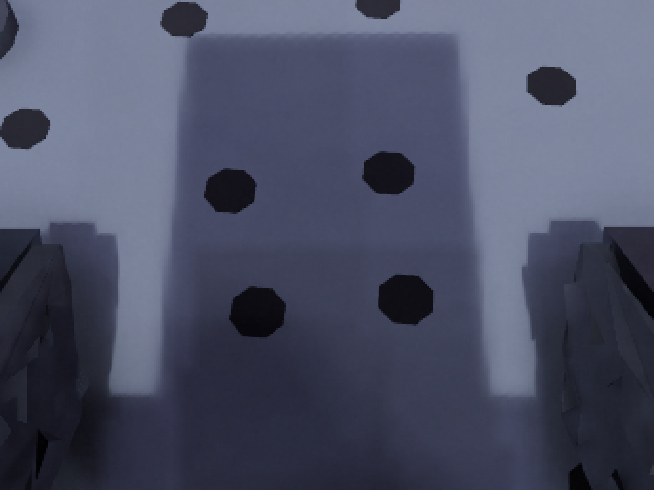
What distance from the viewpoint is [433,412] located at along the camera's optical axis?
0.077 metres

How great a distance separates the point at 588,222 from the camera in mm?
86

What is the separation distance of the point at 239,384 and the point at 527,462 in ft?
0.080

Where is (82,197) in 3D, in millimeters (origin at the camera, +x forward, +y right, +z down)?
(87, -23, -5)

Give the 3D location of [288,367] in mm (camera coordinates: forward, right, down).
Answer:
(79, -3, 10)

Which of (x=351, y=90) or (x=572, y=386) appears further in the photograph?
(x=351, y=90)

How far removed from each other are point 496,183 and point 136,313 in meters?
0.036

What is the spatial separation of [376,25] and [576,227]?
0.030 meters

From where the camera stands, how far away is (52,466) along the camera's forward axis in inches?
2.49

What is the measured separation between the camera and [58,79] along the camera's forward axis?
0.094m

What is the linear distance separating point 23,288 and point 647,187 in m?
0.058

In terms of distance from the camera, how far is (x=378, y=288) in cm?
8.2

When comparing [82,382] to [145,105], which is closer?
[82,382]

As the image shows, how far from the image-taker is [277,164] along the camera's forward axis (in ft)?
0.291

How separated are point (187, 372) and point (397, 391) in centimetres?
1.8

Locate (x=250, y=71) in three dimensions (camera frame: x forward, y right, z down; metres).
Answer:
(0.094, -0.008, -0.018)

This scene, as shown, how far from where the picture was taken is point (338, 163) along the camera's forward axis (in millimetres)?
89

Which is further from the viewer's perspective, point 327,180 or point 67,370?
point 327,180

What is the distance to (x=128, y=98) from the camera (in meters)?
0.093

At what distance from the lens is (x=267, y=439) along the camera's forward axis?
0.076 meters
